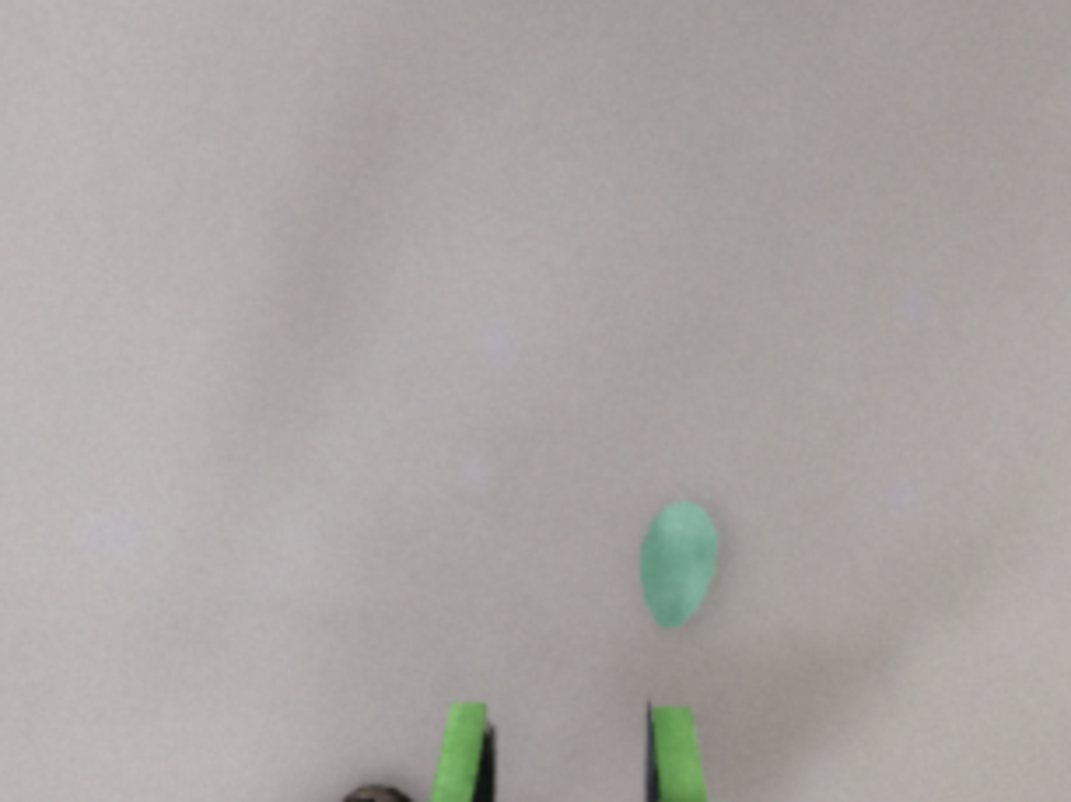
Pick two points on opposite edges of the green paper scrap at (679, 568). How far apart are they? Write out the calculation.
True size ≈ 2.9 cm
Endpoints: (679, 500), (679, 626)
Size in pixels = 626 - 500 = 126 px
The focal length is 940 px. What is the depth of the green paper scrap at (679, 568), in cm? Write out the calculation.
Distance = focal length · true size / size in pixels = 940 · 2.9 / 126 = 21.6 cm
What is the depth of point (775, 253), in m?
0.185
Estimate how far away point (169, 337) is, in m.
0.191
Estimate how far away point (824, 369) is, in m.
0.192
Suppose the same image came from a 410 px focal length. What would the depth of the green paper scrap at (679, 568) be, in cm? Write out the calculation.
Distance = focal length · true size / size in pixels = 410 · 2.9 / 126 = 9.4 cm
